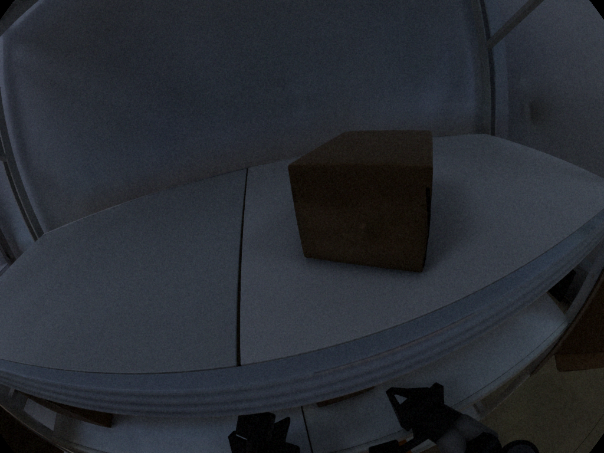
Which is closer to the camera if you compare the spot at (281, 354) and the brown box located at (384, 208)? spot at (281, 354)
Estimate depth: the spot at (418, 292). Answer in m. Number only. 0.159
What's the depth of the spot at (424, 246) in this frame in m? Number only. 0.162
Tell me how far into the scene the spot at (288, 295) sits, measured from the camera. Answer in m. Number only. 0.181
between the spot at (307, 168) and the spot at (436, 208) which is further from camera spot at (436, 208)
